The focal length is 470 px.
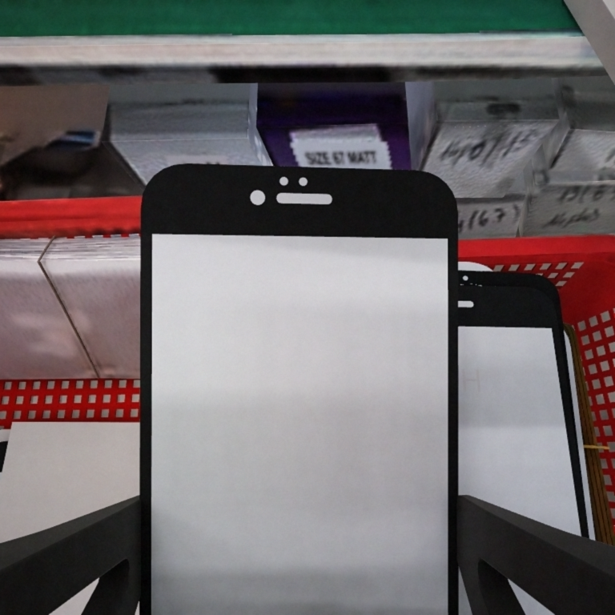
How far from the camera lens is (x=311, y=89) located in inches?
9.14

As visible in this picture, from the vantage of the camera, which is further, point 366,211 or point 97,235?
point 97,235

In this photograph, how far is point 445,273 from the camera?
10.8cm

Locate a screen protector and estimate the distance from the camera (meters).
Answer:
(247, 357), 0.104 meters

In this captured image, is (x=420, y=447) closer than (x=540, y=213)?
Yes

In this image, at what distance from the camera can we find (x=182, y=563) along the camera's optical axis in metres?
0.102

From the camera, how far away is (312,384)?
0.345 ft

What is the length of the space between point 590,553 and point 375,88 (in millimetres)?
218

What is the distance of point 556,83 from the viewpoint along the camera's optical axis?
26.0 cm

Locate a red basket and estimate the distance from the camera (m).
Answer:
(103, 214), 0.201 m

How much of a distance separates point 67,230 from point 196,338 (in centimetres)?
13.5

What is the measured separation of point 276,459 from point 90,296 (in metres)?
0.149

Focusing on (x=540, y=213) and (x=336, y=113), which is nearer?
(x=336, y=113)

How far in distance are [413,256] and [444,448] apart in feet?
0.146

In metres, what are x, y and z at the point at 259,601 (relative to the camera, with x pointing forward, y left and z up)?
(0.104, 0.011, -0.065)

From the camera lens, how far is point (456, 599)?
10.8 cm

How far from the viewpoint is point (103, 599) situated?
0.300 feet

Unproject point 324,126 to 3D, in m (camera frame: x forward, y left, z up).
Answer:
(0.226, -0.008, 0.087)

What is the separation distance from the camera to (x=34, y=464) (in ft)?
0.797
